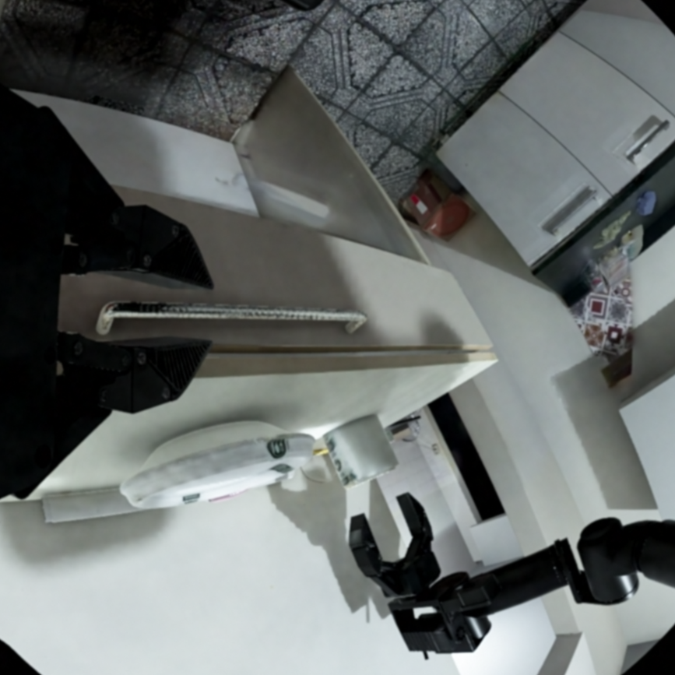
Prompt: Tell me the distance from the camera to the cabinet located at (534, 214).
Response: Roughly 117.4 centimetres

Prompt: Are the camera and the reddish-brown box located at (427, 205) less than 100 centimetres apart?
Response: No

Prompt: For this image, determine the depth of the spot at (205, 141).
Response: Roughly 107.8 centimetres

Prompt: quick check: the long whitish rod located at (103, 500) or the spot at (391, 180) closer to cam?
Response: The long whitish rod located at (103, 500)

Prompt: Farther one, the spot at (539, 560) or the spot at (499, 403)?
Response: The spot at (499, 403)

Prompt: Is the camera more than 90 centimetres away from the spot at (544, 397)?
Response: Yes

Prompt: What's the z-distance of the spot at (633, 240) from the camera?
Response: Roughly 117.2 centimetres

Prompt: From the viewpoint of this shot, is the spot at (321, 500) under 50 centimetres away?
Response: No

